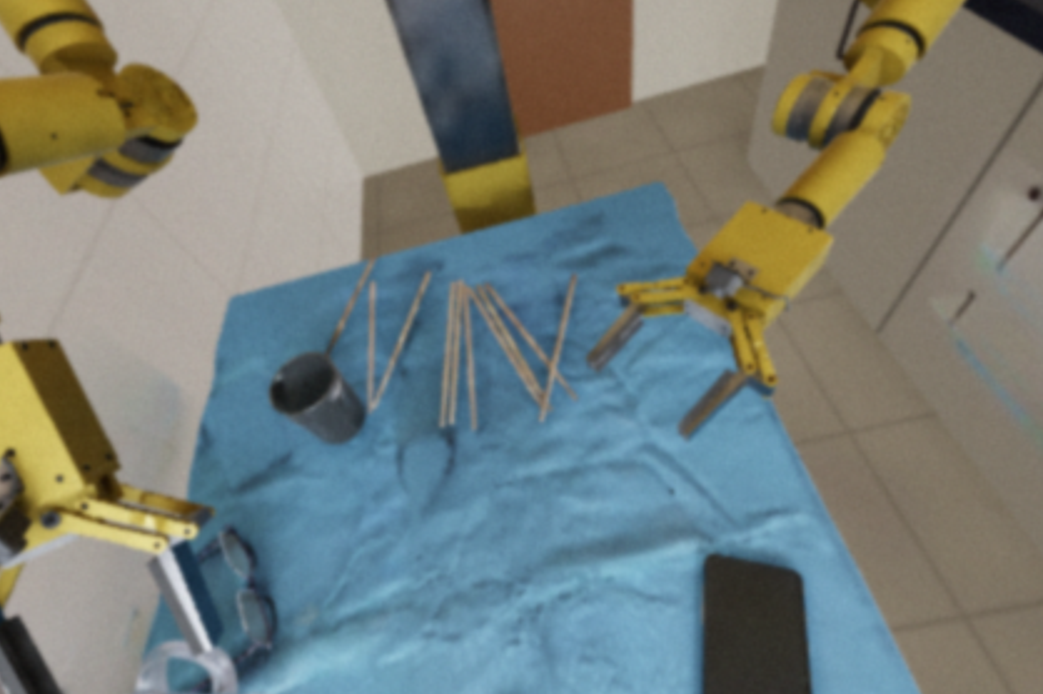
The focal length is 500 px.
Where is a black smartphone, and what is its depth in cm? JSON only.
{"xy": [739, 622], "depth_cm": 43.5}
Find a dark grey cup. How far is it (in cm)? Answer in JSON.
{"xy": [300, 398], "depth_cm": 62.8}
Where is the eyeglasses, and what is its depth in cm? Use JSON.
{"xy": [233, 540], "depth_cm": 57.0}
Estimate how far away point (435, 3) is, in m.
0.692
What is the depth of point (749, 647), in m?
0.424
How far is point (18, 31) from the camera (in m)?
0.486
